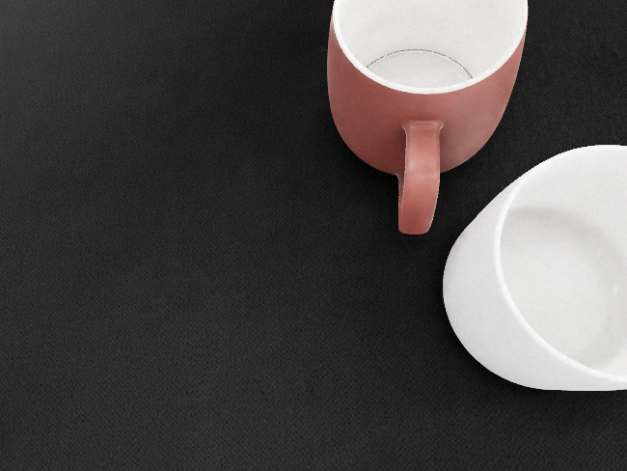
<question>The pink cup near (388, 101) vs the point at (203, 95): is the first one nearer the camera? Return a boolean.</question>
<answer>True</answer>
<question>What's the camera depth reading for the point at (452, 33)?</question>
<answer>25.7cm</answer>
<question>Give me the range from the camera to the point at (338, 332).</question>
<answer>24.7cm</answer>
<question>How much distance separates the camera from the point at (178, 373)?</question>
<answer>25.2cm</answer>
